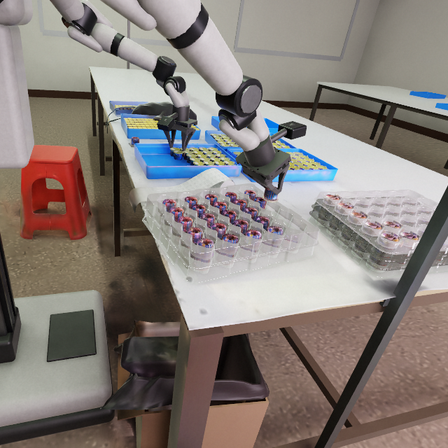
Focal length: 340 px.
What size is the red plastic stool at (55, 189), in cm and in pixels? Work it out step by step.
Actual size ≈ 49.9 cm
Edge pixels: (55, 230), (57, 145)
Size in pixels = √((57 - 55)² + (230 - 145)²) = 85 px
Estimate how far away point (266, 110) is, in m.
2.167
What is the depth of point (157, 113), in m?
1.555
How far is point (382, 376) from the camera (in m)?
1.335
